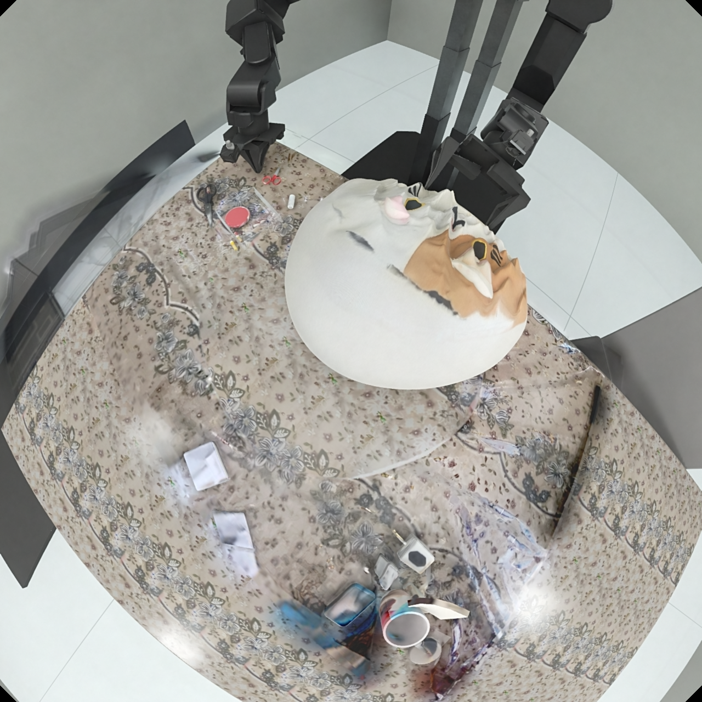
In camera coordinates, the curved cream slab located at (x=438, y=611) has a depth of 31.7 cm.
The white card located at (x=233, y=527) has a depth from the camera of 42.4 cm.
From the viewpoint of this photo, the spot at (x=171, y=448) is 45.3 cm away.
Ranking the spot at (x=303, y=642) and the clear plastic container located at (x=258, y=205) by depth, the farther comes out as the clear plastic container located at (x=258, y=205).
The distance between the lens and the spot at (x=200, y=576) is 40.1 cm.
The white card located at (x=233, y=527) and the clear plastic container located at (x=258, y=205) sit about 54.9 cm from each other.
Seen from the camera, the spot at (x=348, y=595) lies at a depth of 38.8 cm.
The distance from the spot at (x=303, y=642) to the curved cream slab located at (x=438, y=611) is 23.5 cm.
